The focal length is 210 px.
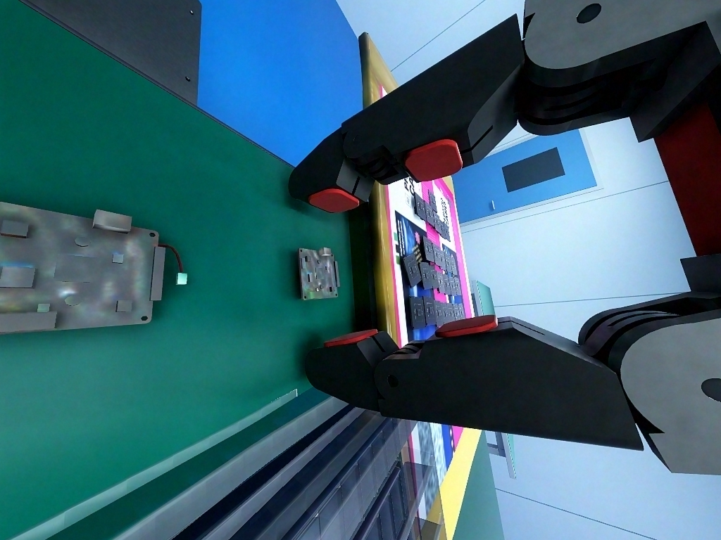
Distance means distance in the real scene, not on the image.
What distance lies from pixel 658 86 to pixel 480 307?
1.56 m

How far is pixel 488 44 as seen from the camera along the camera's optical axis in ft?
0.29

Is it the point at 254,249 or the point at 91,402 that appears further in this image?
the point at 254,249

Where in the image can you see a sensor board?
[415,320]

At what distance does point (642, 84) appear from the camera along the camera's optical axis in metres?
0.08

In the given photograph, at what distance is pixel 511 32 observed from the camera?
0.274ft

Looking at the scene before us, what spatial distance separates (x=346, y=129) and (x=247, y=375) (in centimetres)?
15.8

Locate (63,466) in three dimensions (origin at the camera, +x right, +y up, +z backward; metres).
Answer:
(-0.099, -0.066, -0.070)

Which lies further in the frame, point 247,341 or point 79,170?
point 247,341

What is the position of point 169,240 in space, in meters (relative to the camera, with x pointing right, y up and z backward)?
(-0.095, 0.014, -0.104)

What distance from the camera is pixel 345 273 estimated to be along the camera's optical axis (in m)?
0.22

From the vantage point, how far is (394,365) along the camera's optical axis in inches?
4.09

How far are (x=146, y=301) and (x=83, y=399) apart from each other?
38 mm

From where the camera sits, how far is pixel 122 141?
0.317 feet

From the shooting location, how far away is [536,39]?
0.260 feet

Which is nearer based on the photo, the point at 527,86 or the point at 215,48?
the point at 527,86

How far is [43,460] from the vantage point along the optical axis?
0.07m

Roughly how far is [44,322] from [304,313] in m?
0.12
